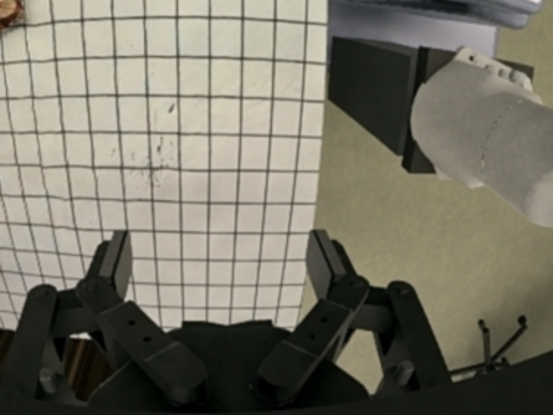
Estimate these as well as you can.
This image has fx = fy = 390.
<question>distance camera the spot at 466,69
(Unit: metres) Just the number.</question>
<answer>0.432</answer>
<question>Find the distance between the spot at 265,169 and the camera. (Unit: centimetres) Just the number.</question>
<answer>51.8</answer>
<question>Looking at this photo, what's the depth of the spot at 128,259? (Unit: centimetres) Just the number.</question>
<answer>17.1</answer>
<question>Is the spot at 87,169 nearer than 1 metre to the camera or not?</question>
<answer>Yes.</answer>
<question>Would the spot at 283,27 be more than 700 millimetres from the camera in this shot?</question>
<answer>No.</answer>
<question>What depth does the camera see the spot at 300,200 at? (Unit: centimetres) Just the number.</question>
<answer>54.9</answer>
